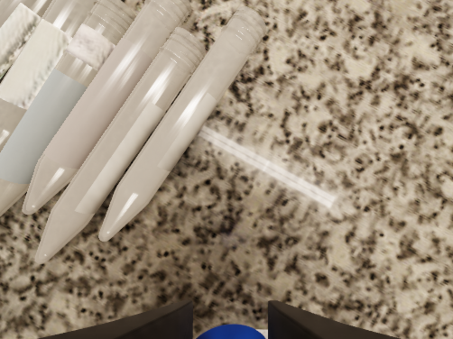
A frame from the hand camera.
Query: Does the hand's line of travel pass the translucent plastic tube located at [63, 222] at a distance of 5 centimetres or less? Yes or no?
Result: No.
